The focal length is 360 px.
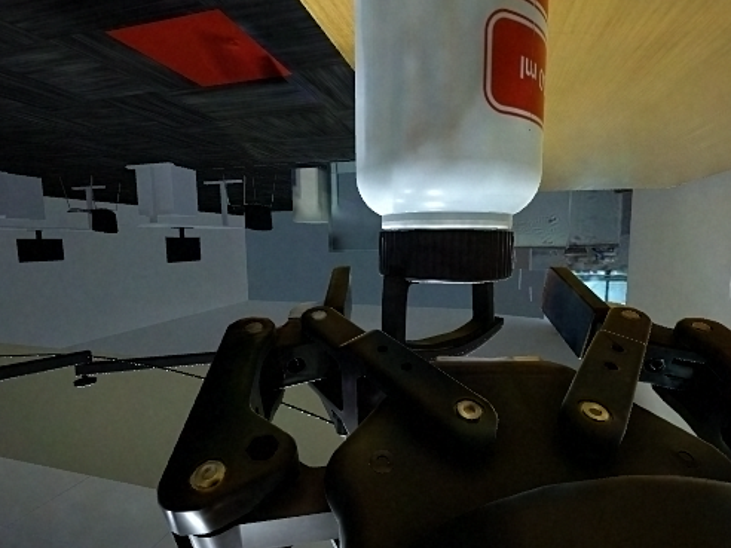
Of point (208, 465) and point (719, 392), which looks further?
point (719, 392)

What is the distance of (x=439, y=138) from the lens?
138 mm

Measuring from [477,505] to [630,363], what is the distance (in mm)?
54

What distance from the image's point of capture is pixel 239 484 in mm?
66

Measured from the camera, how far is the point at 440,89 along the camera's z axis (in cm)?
13.7

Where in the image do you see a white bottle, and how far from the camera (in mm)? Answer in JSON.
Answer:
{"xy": [425, 113], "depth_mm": 139}

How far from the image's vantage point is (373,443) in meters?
0.07

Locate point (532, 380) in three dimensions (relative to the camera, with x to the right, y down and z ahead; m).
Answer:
(0.043, 0.027, 0.090)

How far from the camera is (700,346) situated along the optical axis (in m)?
0.10

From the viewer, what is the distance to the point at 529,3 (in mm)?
139

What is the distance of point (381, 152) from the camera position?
0.15 metres

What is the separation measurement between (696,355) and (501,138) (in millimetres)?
97

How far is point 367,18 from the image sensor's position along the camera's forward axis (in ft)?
0.51

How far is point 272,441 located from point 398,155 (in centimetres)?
11.3

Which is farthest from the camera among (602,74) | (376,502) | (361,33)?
(602,74)

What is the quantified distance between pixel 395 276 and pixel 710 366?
11.2cm

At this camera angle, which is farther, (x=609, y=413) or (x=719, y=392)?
(x=719, y=392)

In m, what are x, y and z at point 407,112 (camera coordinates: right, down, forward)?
(0.017, -0.064, 0.142)
